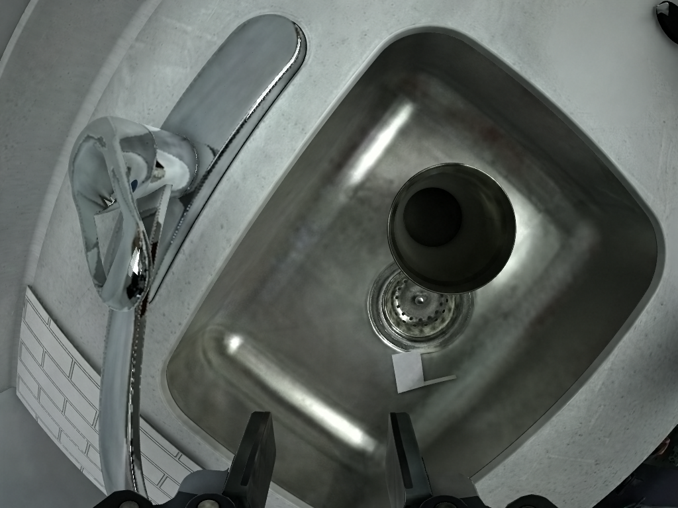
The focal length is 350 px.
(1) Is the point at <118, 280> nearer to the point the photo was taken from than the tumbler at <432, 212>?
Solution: yep
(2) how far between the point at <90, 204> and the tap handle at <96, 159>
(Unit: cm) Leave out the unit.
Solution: 2.1
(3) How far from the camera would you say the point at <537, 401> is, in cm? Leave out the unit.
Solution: 24.6
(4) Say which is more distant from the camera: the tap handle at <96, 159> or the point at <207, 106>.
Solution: point at <207, 106>
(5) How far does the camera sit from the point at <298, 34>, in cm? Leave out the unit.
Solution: 19.2
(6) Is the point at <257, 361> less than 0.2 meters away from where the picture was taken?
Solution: nope
